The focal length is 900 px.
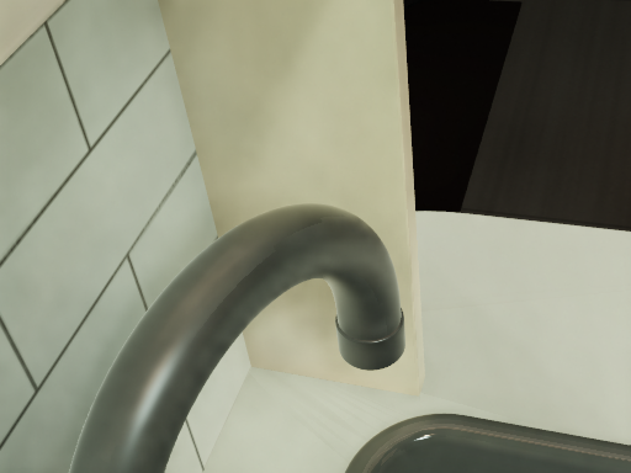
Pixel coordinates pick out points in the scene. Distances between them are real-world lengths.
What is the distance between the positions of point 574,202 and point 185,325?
110.4 cm

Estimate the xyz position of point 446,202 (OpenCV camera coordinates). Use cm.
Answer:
(18.2, -4.7, 124.7)

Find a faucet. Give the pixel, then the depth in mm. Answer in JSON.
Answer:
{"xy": [272, 264], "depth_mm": 203}

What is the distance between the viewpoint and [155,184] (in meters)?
0.26

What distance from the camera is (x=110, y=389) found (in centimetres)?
18.7

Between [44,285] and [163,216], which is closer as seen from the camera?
[44,285]

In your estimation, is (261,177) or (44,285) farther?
(261,177)

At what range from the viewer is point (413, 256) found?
0.29 meters

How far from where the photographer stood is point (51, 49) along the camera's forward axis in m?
0.21

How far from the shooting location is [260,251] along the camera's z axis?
0.20 meters

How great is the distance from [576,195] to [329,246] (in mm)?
1076

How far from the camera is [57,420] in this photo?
231 mm

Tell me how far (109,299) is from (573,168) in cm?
111.9

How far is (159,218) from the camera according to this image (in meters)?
0.27

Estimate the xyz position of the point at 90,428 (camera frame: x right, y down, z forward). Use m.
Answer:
(-0.047, 0.040, 0.187)

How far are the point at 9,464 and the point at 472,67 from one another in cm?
135.9

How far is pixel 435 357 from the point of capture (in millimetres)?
351

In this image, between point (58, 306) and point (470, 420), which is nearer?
point (58, 306)
